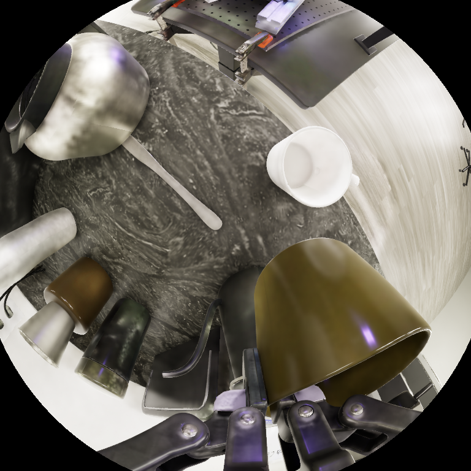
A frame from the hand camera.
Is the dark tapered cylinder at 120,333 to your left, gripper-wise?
Yes

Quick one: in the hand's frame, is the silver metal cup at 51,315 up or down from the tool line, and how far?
Down 5.7 cm

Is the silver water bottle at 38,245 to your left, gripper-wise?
Yes

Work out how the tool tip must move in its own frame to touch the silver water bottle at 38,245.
Left 29.9 cm; up 4.7 cm; forward 6.6 cm

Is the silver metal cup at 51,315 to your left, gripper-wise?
Yes

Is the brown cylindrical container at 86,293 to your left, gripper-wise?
Yes

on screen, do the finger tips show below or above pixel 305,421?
Above

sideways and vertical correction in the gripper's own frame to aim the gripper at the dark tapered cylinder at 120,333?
Left 20.6 cm; down 11.0 cm

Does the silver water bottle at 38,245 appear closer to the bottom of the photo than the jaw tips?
No

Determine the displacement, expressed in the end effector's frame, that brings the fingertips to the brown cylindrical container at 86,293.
Left 26.0 cm; down 4.0 cm; forward 12.5 cm

